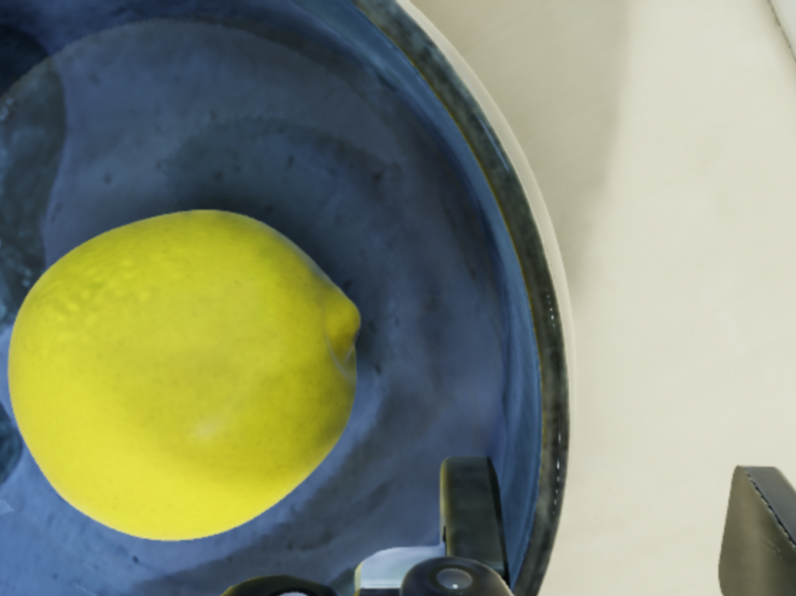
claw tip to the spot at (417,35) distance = 8.0 cm
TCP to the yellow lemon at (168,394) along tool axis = 2.9 cm
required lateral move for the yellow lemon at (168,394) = Left
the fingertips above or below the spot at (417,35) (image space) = Below
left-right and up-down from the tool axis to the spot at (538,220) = Left 1.0 cm / up 4.3 cm
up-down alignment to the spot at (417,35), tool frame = Up 7.1 cm
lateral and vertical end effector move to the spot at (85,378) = Left 9.1 cm / up 1.2 cm
